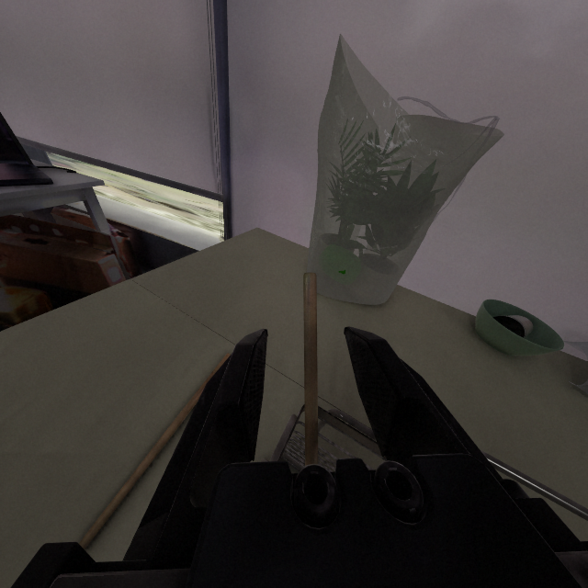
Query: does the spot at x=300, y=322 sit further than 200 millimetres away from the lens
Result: yes
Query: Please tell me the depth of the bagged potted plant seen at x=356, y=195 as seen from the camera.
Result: 274 millimetres
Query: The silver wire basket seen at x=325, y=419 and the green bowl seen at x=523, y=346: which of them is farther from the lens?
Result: the green bowl
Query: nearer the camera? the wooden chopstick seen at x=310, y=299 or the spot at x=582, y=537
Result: the wooden chopstick seen at x=310, y=299
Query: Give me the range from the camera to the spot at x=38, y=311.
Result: 888 millimetres
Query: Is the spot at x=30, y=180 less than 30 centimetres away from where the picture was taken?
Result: no
